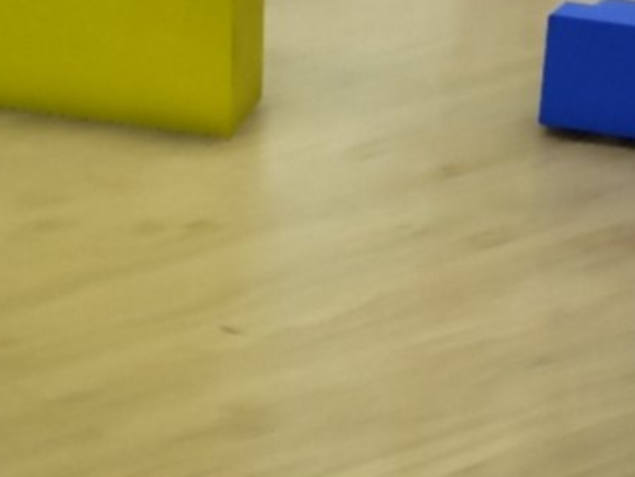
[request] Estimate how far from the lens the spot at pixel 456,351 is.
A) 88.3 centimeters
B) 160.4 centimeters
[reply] A
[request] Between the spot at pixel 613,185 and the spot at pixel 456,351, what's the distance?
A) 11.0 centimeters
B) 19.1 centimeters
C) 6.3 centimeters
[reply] A
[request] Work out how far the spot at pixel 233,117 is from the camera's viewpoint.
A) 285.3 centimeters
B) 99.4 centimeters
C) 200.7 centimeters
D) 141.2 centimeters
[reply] B
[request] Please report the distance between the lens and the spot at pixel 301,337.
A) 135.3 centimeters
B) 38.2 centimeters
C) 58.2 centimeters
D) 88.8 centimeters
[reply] D
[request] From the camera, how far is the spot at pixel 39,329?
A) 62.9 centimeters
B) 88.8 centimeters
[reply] B
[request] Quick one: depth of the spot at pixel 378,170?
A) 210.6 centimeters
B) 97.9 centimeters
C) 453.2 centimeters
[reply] B
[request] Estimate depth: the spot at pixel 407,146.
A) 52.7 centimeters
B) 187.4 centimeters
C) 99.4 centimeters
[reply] C
